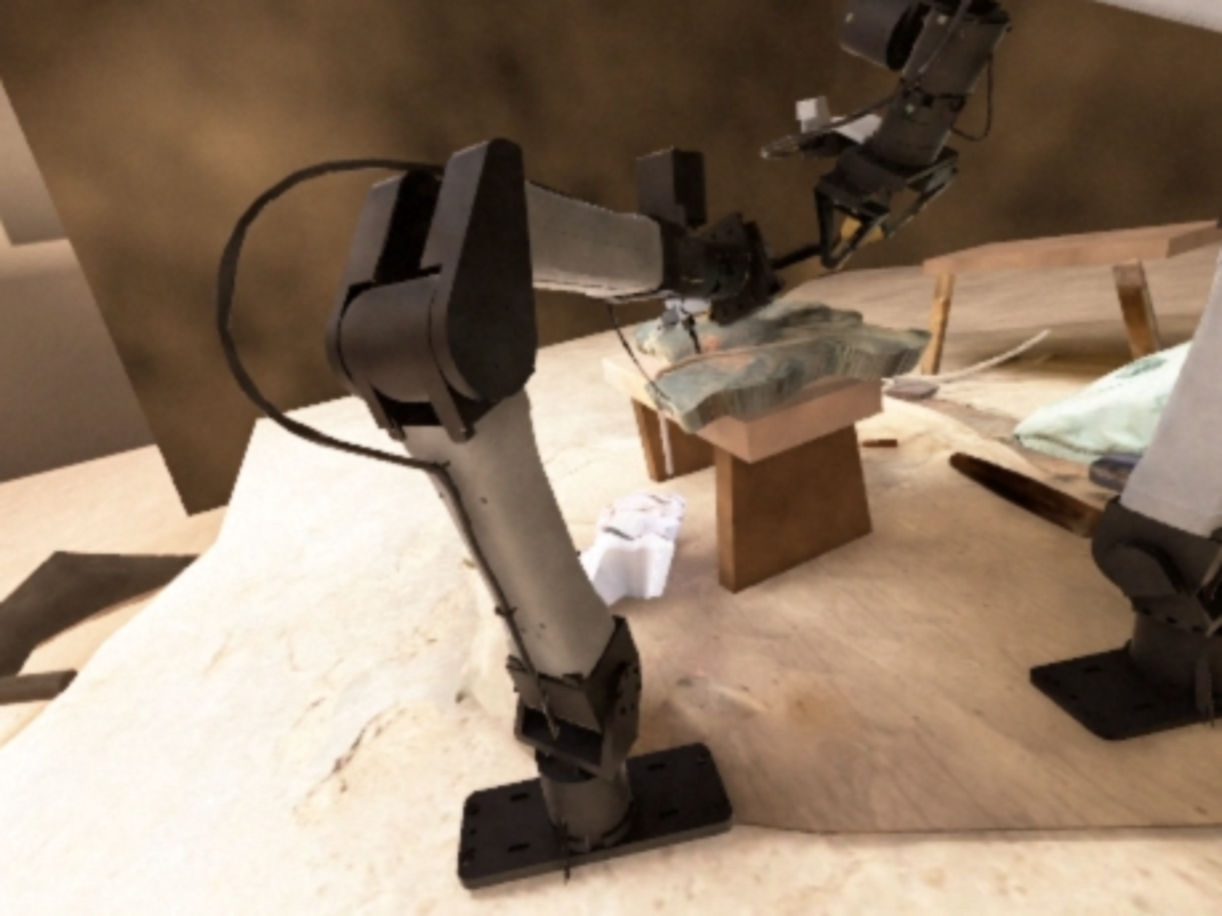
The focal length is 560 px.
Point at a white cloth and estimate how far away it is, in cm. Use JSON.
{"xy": [645, 560], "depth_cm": 62.3}
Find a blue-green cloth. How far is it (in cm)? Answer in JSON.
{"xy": [903, 350], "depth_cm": 52.5}
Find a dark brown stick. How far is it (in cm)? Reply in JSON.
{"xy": [1015, 488], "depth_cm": 70.1}
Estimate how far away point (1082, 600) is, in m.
0.536
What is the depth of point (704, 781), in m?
0.424
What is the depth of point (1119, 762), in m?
0.386
